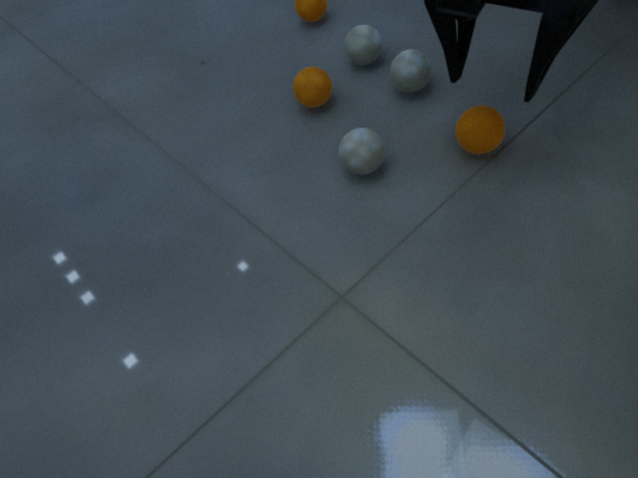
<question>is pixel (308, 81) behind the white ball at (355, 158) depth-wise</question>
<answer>yes</answer>
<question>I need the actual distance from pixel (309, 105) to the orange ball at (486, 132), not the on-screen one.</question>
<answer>18.9 cm</answer>
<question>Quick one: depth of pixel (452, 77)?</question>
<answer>41.3 cm</answer>
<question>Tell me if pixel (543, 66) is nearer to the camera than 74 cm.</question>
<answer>yes</answer>
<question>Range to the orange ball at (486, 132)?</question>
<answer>41.4 cm</answer>
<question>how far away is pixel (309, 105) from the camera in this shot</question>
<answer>52.4 cm</answer>
